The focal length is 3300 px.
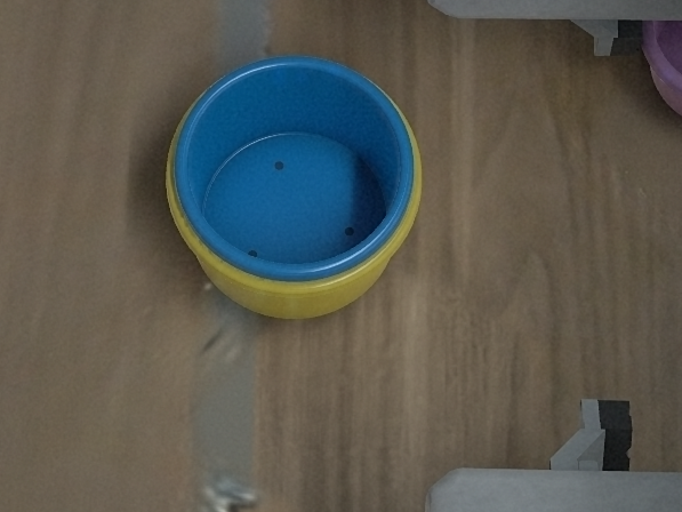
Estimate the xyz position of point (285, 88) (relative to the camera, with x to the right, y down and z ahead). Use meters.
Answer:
(-0.018, -0.054, 1.068)

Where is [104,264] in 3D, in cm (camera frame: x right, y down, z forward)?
(-7.8, 0.3, 108.4)

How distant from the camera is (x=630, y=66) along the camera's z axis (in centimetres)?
111.3

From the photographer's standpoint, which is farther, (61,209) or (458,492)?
(61,209)

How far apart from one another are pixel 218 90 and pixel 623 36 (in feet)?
0.43

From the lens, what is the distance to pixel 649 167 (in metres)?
1.10

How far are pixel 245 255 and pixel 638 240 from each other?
0.14 metres

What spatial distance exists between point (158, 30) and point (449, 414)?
6.58 inches

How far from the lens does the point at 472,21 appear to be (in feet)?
3.67

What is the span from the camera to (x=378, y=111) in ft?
3.46

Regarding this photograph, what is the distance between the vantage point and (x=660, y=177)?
1099 mm

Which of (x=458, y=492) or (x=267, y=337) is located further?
(x=267, y=337)

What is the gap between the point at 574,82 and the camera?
3.645 ft

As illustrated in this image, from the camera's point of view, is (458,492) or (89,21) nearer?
(458,492)

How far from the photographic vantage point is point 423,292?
1.08 metres

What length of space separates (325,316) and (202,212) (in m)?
0.05

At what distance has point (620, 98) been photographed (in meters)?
1.11
